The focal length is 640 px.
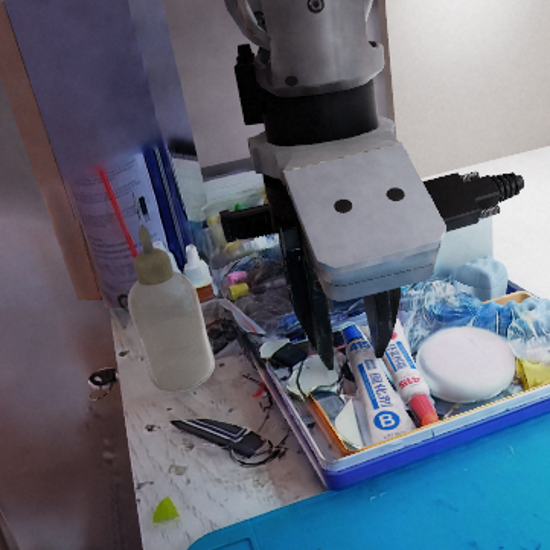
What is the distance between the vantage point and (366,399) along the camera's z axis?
309mm

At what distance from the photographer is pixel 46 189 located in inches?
18.42

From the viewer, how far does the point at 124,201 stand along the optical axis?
447 millimetres

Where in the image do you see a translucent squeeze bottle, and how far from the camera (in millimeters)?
(185, 335), 360 millimeters

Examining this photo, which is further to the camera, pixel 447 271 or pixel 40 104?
pixel 40 104

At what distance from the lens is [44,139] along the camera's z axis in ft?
1.472

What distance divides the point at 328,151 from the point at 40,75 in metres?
0.258

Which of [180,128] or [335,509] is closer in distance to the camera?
[335,509]

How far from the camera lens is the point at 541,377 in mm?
307

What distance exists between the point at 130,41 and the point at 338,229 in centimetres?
23.8

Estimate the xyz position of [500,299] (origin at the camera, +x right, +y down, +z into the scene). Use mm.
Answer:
(135, 15, 377)

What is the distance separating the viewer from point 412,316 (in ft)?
1.198

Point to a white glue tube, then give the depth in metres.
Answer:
(389, 412), 0.300 metres

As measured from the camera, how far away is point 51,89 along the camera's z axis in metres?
0.429

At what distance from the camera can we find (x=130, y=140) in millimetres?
424

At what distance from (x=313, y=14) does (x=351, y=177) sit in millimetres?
60

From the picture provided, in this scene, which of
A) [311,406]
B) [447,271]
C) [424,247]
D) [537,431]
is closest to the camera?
[424,247]

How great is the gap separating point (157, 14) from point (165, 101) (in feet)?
0.167

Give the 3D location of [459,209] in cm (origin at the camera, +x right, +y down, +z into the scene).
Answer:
(6.5, -2.3, 22.5)
